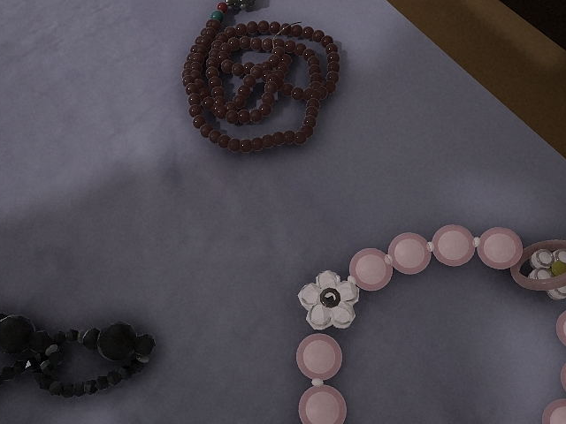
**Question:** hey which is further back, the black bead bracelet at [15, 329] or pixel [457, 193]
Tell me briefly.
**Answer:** Pixel [457, 193], I'd say.

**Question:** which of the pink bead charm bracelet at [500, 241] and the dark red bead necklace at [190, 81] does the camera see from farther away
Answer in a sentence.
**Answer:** The dark red bead necklace is deeper.

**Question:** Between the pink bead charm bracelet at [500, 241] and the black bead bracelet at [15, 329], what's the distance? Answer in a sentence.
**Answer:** My estimate is 13.9 centimeters.

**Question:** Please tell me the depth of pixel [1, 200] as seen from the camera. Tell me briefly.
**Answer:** 17.3 centimeters, roughly.

